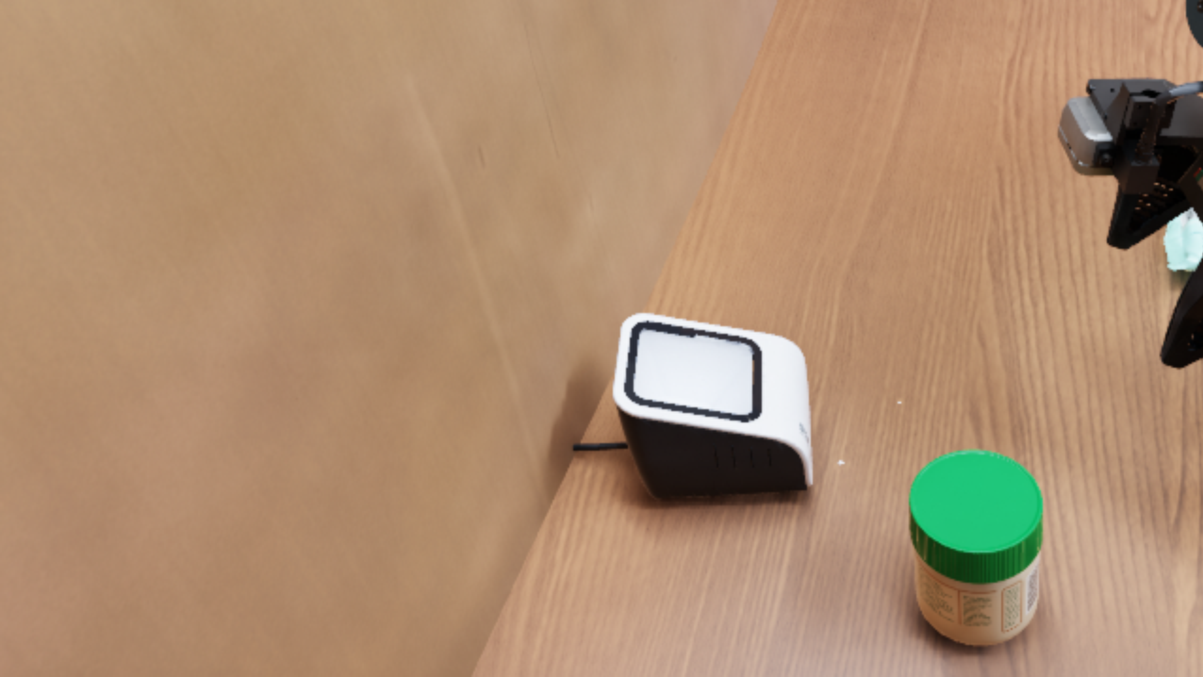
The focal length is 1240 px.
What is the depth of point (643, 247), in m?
0.90
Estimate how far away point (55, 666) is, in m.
0.41
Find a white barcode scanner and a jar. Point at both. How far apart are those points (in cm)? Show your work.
White barcode scanner: pixel (685, 412), depth ≈ 70.5 cm
Jar: pixel (941, 602), depth ≈ 63.5 cm
Difference in the image plane ≈ 16.0 cm
Depth difference = 70.5 − 63.5 = 7.0 cm
Straight-line distance = √(difference in the image plane² + depth difference²) = √(16.0² + 7.0²) = 17.5 cm
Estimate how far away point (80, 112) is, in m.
0.42
